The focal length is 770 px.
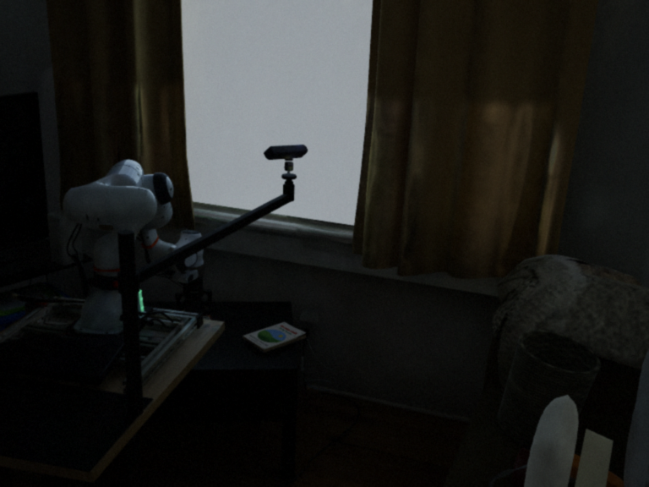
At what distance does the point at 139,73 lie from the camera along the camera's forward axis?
9.248 ft

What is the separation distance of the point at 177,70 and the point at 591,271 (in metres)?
1.673

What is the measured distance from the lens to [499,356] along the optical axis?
2.464 m

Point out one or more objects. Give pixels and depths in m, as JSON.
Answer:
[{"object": "white picture cover book", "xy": [280, 337], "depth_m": 2.783}, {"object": "pale rectangular strip", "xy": [592, 467], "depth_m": 1.842}]

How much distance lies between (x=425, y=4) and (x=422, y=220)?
0.724 metres

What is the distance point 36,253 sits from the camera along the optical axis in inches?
129.08

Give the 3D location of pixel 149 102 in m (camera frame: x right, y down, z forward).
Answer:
(-0.669, -0.537, 2.921)

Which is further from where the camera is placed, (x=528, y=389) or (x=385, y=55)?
(x=385, y=55)

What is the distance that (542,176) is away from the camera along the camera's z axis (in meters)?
2.597

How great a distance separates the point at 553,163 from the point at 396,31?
67.0cm

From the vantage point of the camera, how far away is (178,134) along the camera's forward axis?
3.021m

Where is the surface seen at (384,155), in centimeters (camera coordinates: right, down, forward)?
(20.8, -30.8, 266.8)

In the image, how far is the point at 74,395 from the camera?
1919 mm

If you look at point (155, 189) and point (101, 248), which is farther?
point (155, 189)

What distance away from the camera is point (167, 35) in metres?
2.926

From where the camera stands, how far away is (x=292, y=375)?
2647 mm

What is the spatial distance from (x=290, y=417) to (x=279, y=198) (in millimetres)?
883

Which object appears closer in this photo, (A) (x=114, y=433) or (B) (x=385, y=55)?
(A) (x=114, y=433)
